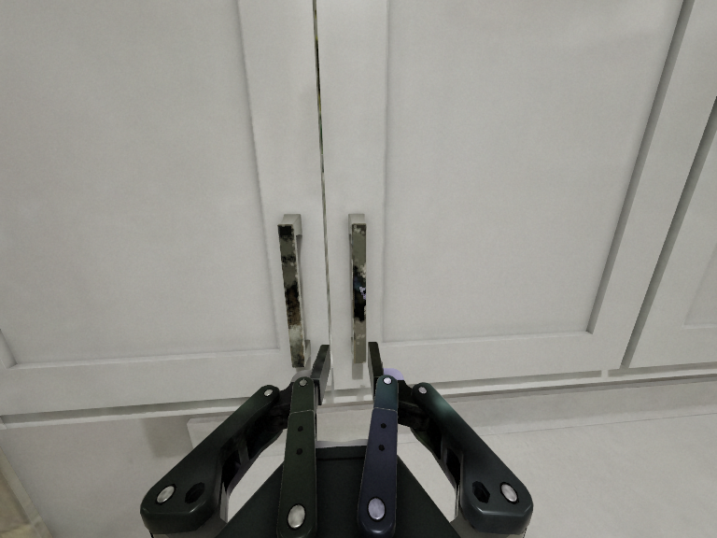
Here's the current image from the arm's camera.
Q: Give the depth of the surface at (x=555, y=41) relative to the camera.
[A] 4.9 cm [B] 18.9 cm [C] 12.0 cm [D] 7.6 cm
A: B
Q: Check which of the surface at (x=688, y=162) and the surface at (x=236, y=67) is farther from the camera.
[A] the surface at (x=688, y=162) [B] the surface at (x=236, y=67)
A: A
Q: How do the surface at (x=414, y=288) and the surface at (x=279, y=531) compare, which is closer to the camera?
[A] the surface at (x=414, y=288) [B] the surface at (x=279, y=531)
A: B
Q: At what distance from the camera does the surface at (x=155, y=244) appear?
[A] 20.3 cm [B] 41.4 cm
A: A
